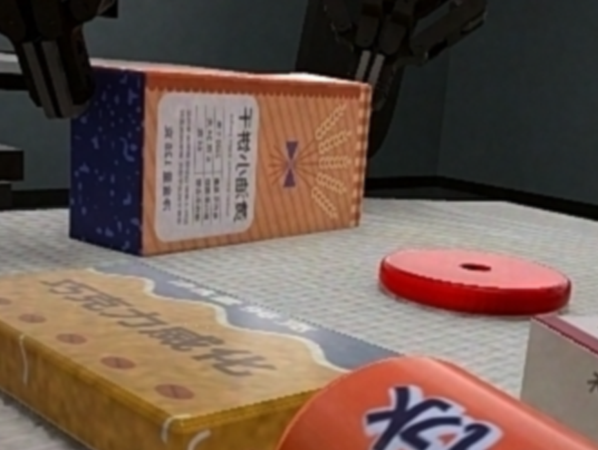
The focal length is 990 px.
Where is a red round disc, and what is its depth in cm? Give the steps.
Position in the image: (403, 274)
Opposite edges: (378, 270), (570, 294)
Apparent span = √((570 - 378)² + (294 - 270)²) = 193 px
Actual span ≈ 9.2 cm
Distance from the camera = focal length × actual span / apparent span = 990 × 9.2 / 193 = 47.2 cm
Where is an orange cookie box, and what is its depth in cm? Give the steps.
Position in the image: (144, 133)
Opposite edges: (213, 248), (223, 72)
Apparent span = √((223 - 213)² + (248 - 72)²) = 176 px
Actual span ≈ 9.2 cm
Distance from the camera = focal length × actual span / apparent span = 990 × 9.2 / 176 = 51.8 cm
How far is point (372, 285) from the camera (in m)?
0.49
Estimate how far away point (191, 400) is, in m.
0.25
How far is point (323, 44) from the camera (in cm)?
229.8
